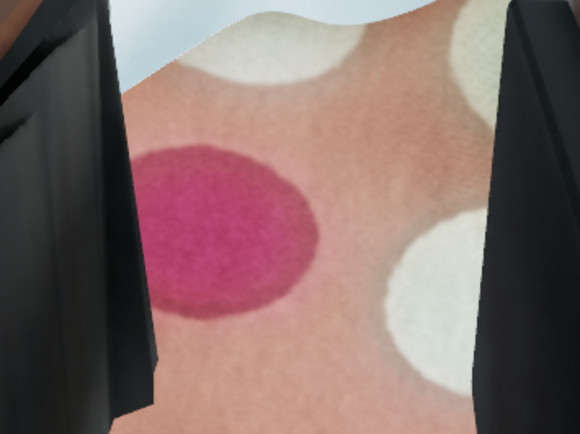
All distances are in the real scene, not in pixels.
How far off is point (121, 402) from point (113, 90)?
~19 mm
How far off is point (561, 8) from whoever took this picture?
~59 mm
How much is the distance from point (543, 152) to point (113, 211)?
~27 mm
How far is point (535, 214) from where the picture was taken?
~50 mm
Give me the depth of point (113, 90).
~63 mm
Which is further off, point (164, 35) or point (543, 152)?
point (164, 35)
